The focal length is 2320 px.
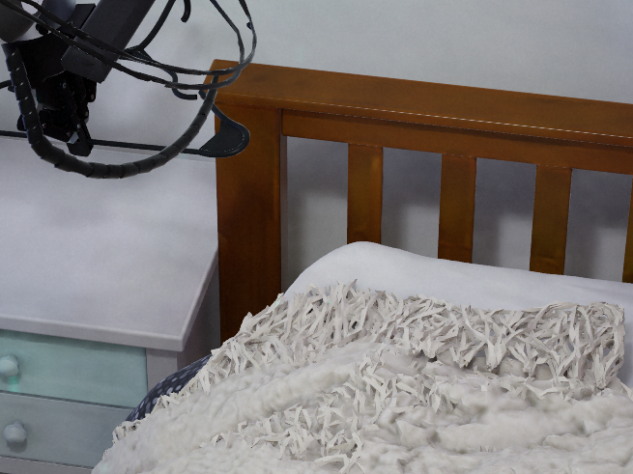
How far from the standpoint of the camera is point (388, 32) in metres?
2.537

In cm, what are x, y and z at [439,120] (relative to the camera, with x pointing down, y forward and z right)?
(-11.9, 235.3, 12.4)

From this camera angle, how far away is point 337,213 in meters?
2.695

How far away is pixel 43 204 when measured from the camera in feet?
8.486

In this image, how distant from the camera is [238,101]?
2.389m

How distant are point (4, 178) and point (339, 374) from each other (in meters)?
0.624

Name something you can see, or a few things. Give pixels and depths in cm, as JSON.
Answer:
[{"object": "black clothes hanger", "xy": [215, 148], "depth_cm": 222.5}]

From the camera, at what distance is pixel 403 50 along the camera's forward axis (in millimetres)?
2547

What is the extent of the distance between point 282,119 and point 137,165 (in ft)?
1.635

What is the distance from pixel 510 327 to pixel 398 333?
0.108 meters

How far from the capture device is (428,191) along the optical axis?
8.699ft

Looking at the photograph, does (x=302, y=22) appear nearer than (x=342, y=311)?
No

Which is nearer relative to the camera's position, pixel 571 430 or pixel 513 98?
pixel 571 430

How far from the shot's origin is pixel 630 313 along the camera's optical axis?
7.716 feet

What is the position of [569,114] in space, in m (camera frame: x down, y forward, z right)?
(-0.124, 2.353, 0.257)

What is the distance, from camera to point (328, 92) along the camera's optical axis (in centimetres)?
238.5

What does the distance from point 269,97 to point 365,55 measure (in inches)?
8.49

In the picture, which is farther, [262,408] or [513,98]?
[513,98]
